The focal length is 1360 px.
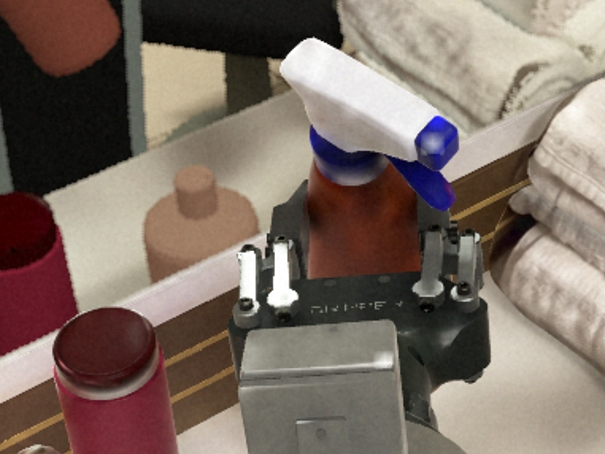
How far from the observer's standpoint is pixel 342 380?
0.335 m

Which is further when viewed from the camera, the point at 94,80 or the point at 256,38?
the point at 256,38

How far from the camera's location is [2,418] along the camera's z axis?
85.2cm

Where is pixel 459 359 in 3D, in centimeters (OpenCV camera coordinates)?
(5.5, 4.6, 47.6)

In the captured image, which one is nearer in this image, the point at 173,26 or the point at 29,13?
the point at 29,13

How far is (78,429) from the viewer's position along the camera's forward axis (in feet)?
2.558

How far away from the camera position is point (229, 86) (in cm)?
80.7

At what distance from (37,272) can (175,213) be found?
9.2 cm

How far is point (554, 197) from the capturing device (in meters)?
0.985

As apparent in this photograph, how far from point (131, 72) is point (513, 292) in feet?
1.254

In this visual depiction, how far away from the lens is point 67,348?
2.514 feet

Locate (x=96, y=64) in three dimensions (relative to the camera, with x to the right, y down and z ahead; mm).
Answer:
(-112, -88, 743)

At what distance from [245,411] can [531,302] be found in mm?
684

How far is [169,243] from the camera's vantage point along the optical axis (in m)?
0.850

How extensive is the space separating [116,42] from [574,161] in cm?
36.6

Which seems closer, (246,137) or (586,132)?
(246,137)

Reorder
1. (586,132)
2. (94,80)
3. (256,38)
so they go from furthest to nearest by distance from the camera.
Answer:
1. (586,132)
2. (256,38)
3. (94,80)

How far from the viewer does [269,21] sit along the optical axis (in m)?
0.797

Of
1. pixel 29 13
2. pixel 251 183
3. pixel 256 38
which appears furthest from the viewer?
pixel 251 183

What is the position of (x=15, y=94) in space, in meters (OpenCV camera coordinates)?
(-0.151, -0.070, 0.723)

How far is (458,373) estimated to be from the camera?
479 millimetres

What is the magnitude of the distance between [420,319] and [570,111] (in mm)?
521

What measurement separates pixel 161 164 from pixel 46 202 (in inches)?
2.89
